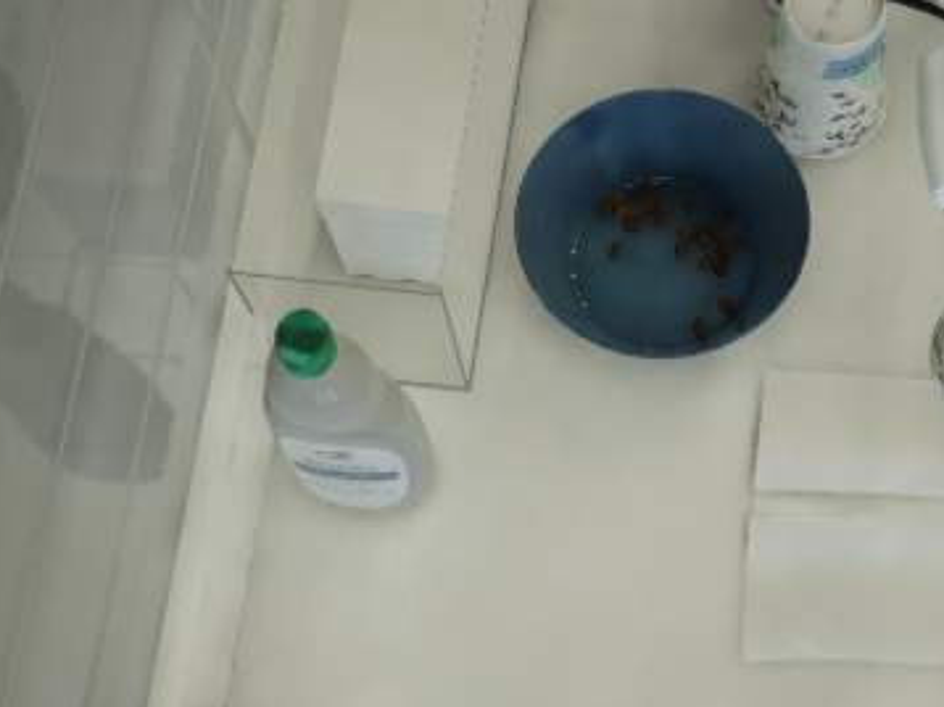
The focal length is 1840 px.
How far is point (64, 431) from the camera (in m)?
0.803
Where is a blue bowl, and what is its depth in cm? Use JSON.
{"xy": [660, 141], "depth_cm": 114.5}
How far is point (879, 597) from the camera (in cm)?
108.0
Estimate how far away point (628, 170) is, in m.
1.159
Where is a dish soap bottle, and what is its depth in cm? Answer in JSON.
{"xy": [357, 441], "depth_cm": 98.1}
